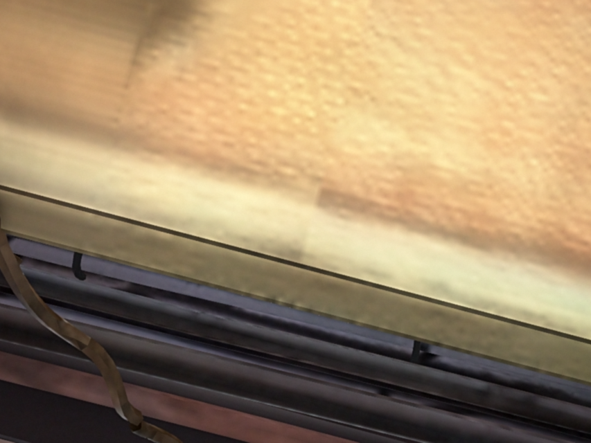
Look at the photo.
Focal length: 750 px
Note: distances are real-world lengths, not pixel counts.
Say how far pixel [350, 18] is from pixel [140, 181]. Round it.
Roughly 1 inch.

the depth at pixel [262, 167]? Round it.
I'd estimate 3 inches.

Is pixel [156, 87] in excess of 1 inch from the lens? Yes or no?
Yes

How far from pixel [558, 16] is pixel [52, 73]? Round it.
They're about 2 inches apart.

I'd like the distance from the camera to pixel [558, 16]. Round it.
3 inches or so.

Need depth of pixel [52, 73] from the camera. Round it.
I'd say 3 inches.

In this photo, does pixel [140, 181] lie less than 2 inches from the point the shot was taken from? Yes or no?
No

